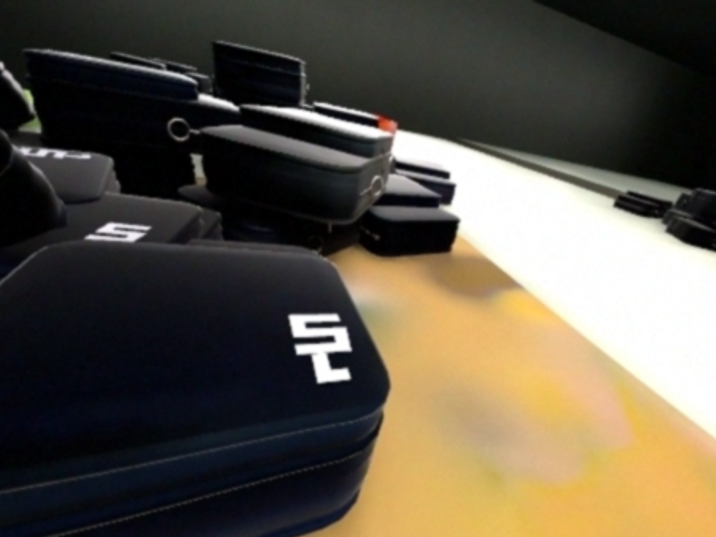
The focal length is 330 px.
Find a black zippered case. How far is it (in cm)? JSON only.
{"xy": [346, 168], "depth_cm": 24.1}
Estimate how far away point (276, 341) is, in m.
0.12
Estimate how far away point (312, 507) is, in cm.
12.4
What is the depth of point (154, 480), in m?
0.09
